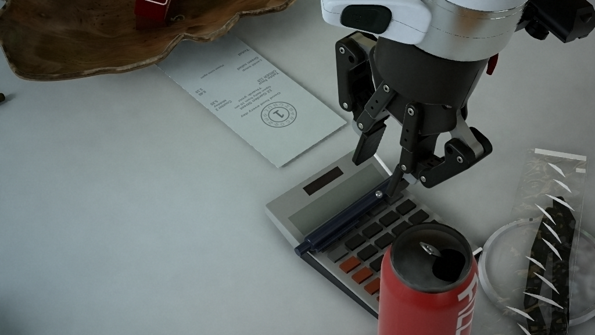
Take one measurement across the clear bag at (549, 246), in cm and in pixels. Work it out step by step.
True size ≈ 5.7 cm
Edge pixels: (503, 241), (576, 249)
Apparent size = √((576 - 503)² + (249 - 241)²) = 73 px
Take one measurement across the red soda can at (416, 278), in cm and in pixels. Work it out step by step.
True size ≈ 6.5 cm
Edge pixels: (380, 277), (478, 282)
Apparent size = √((478 - 380)² + (282 - 277)²) = 98 px
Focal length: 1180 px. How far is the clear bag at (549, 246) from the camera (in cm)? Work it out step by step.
Distance = focal length × true size / apparent size = 1180 × 5.7 / 73 = 92.1 cm
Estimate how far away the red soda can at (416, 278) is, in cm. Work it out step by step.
Distance = focal length × true size / apparent size = 1180 × 6.5 / 98 = 78.3 cm
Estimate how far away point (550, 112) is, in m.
1.035
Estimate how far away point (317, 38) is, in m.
1.108
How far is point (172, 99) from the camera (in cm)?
105.8
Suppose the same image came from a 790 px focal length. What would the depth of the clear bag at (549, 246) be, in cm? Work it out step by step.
Distance = focal length × true size / apparent size = 790 × 5.7 / 73 = 61.7 cm
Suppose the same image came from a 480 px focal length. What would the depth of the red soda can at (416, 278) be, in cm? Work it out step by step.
Distance = focal length × true size / apparent size = 480 × 6.5 / 98 = 31.8 cm
